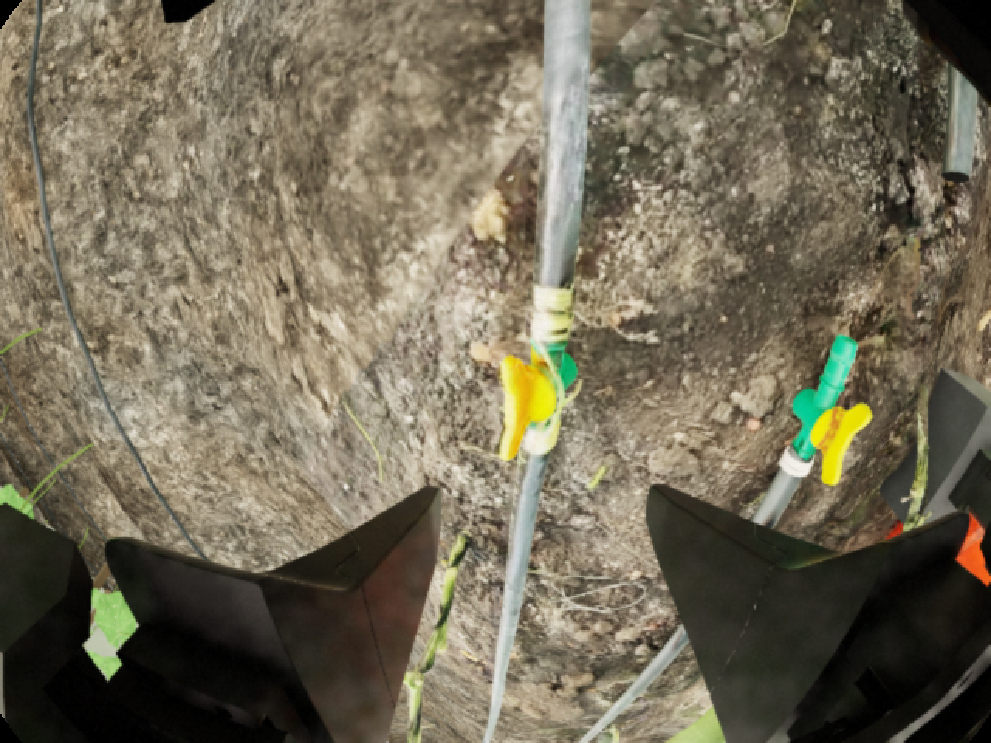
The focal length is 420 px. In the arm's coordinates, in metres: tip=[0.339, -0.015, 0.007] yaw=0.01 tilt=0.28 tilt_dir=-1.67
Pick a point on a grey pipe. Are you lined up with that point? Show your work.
Grey pipe: at (765, 516)
Where the gripper would land: (534, 349)
Error right in the picture: about 0.163 m
Error up in the picture: about -0.111 m
Picture right, in the arm's axes = (cos(yaw), sin(yaw)) = (cos(0.01), sin(0.01)) = (1.000, 0.010)
Picture up, in the arm's axes = (-sin(yaw), cos(yaw)) = (-0.010, 1.000)
Move = error right * picture right + error up * picture up = 0.163 * (1.000, 0.010) + (-0.111) * (-0.010, 1.000) = (0.164, -0.109) m
New position = tip + move = (0.339, -0.015) + (0.164, -0.109) = (0.503, -0.124) m
Distance to move = sqrt(0.164^2 + (-0.109)^2) = 0.197 m
Lined up (within 0.02 m)? 0.197 >= 0.02, so no
